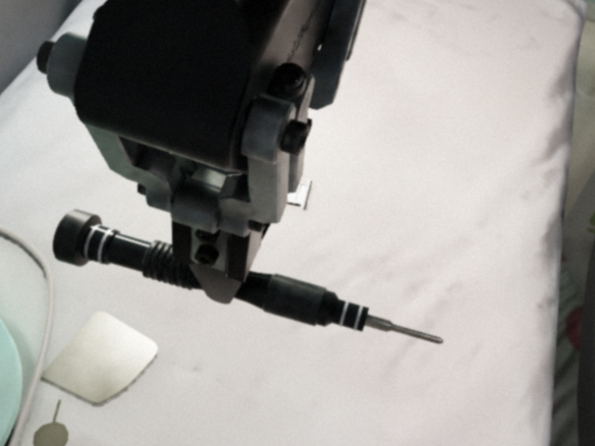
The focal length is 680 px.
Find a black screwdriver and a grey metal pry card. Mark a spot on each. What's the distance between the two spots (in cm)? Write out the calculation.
Black screwdriver: at (147, 258), depth: about 20.9 cm
Grey metal pry card: at (84, 360), depth: about 32.3 cm
Difference in the image plane: about 8.8 cm
Depth difference = 32.3 - 20.9 = 11.4 cm
Total distance = sqrt(difference in the image plane^2 + depth difference^2) = sqrt(8.8^2 + 11.4^2) = 14.4 cm
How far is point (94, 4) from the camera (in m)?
0.51
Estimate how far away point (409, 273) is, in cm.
37.9
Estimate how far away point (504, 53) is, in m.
0.53
